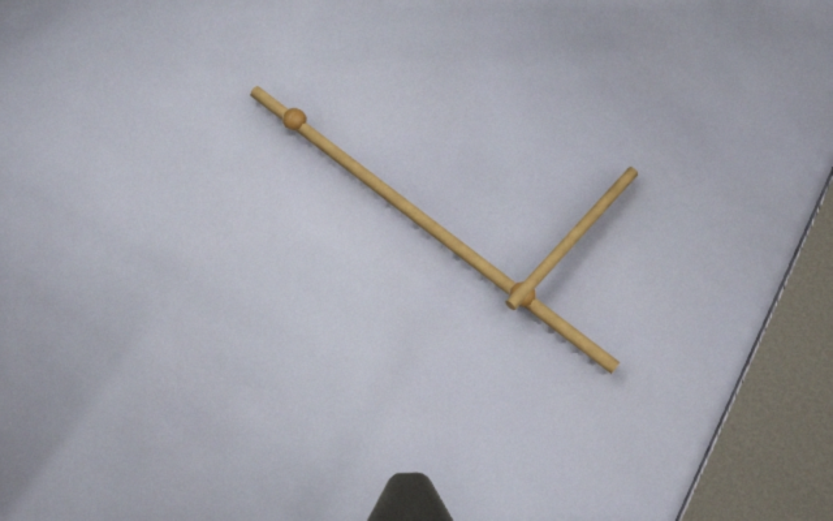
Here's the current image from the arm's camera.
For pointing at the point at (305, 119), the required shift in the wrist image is up.
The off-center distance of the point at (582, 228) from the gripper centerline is 3.5cm right.
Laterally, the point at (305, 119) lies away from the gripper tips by 2.1cm left.
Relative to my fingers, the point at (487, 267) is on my right.
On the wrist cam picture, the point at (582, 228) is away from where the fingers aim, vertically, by 0.5cm up.
